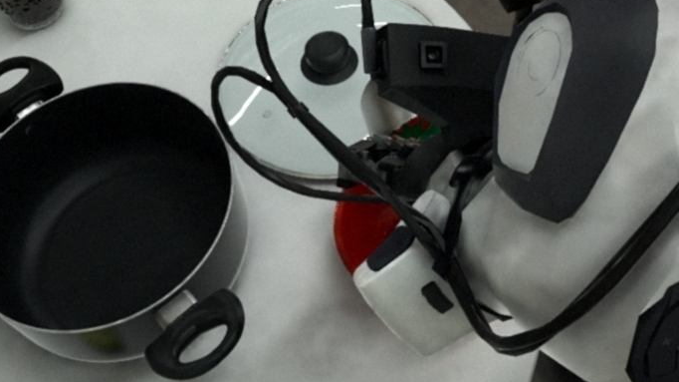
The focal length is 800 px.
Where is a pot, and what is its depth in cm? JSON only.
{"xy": [132, 212], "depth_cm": 78.1}
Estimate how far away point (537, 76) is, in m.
0.330
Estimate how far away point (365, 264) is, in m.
0.434
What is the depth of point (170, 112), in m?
0.756
